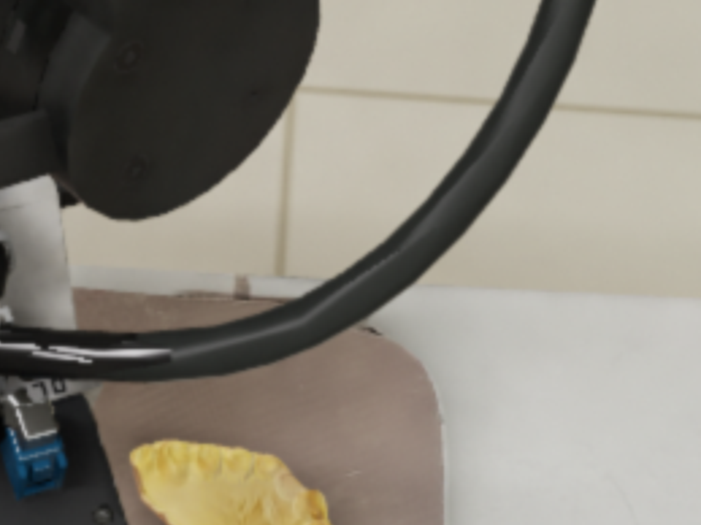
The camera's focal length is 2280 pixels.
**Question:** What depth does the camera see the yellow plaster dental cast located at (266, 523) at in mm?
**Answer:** 603 mm

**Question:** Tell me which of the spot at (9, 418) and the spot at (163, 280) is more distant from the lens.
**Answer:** The spot at (163, 280)

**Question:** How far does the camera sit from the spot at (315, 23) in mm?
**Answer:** 403 mm

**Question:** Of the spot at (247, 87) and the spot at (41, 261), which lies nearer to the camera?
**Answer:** The spot at (247, 87)

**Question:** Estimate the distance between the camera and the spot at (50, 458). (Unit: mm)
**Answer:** 422 mm

